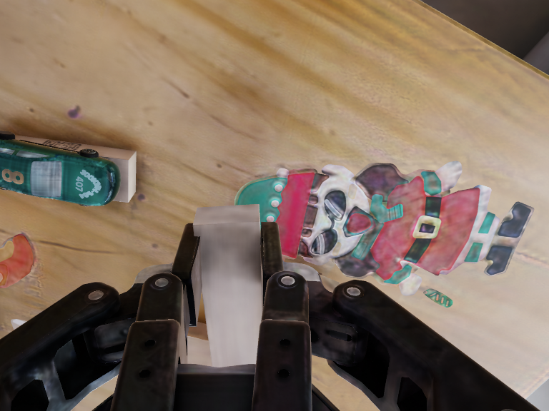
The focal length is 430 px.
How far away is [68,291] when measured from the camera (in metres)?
0.265

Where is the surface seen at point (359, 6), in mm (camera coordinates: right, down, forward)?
(39, -93, 200)

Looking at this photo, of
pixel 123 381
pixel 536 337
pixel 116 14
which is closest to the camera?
pixel 123 381

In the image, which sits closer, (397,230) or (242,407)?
(242,407)

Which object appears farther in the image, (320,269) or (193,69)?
(320,269)

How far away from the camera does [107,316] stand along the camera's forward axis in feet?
0.381

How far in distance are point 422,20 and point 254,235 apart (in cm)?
13.3

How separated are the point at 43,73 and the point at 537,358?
0.351 metres

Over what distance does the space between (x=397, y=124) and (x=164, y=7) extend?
12.9 cm

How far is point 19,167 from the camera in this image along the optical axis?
192 millimetres

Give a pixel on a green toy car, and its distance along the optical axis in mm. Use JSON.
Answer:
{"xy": [28, 159], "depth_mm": 193}

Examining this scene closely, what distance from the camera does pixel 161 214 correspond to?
9.59 inches

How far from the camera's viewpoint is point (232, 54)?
207 millimetres

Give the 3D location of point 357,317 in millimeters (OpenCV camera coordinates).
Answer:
(22, 30, 116)

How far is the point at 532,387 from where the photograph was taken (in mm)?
311

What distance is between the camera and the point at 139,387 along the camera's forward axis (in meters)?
0.085

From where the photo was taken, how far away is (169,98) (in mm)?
215

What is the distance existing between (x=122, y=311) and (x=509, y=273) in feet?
0.779
